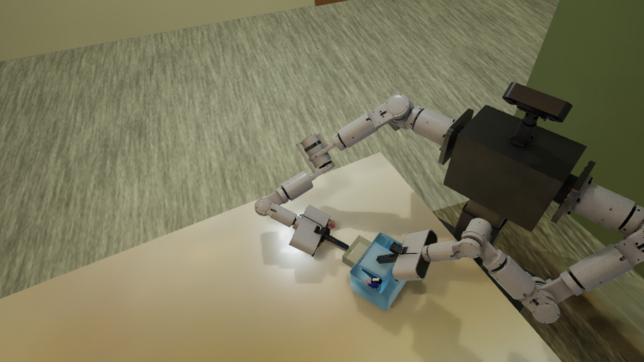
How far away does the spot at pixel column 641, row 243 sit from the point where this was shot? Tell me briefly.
Its depth is about 965mm.

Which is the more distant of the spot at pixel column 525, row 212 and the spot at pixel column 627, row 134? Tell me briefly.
It's the spot at pixel column 627, row 134.

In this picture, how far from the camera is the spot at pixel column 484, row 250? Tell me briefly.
Somewhere near 1027mm.

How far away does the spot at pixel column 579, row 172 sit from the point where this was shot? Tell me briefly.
I'd say 1901mm.

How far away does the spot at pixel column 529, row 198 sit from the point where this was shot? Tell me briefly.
Estimated at 1105mm.

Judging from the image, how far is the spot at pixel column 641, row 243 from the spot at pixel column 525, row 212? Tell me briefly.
Estimated: 272mm.

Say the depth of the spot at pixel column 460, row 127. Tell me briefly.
Approximately 1230mm.

